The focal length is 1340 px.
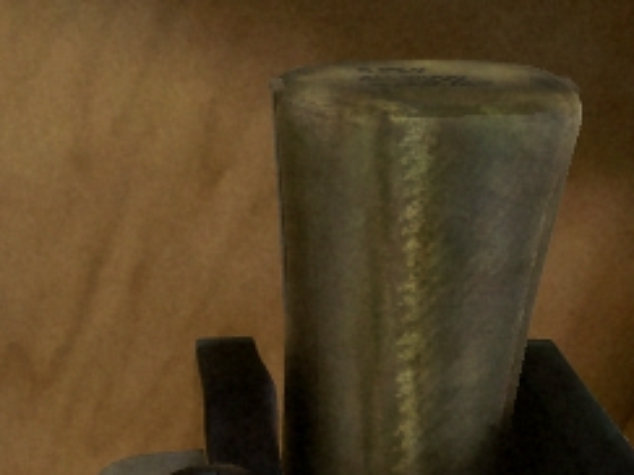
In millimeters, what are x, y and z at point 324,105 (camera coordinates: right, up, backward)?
(1, 13, -138)

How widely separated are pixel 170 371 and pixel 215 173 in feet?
0.180

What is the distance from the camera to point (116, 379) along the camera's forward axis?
0.348m

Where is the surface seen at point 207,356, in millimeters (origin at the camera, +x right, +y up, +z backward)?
(-13, -14, -157)

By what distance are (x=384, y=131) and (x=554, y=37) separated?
8.11 inches

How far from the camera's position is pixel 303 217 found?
0.470 feet

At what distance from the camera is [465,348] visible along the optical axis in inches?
5.79

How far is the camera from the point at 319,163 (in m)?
0.139

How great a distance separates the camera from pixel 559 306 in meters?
0.357

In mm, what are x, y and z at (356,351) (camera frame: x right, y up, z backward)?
(4, -12, -146)

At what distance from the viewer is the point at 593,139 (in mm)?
343

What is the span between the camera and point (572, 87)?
0.484 ft

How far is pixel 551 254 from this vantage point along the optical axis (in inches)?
13.84

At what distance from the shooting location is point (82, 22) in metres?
0.318
